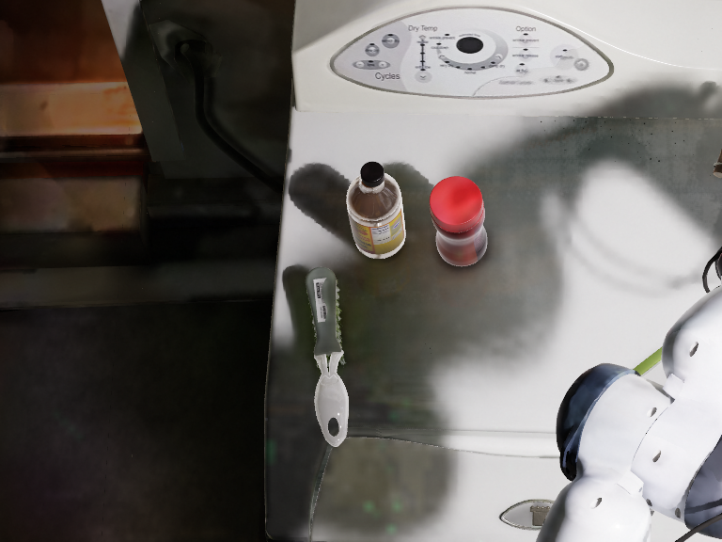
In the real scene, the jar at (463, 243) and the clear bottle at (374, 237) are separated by 0.11m, point to point.
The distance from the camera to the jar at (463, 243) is 2.74m.
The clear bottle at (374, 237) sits 2.75m from the camera.
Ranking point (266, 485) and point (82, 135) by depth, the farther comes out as point (82, 135).
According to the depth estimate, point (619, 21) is 2.83m from the camera.
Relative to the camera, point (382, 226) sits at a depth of 2.72m.
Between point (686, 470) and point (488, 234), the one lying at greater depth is point (488, 234).
